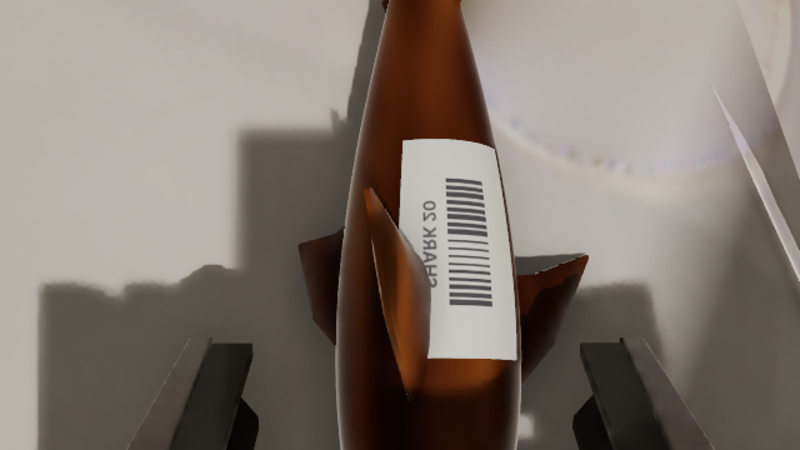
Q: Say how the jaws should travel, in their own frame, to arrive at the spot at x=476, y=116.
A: right: 13 millimeters, up: 44 millimeters, forward: 24 millimeters
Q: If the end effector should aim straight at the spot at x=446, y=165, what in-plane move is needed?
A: right: 6 millimeters, up: 38 millimeters
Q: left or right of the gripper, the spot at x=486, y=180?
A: right
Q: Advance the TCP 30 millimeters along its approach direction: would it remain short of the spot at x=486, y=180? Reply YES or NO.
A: NO
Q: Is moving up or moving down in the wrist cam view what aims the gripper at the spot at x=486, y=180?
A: up
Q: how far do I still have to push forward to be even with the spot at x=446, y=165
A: approx. 12 millimeters
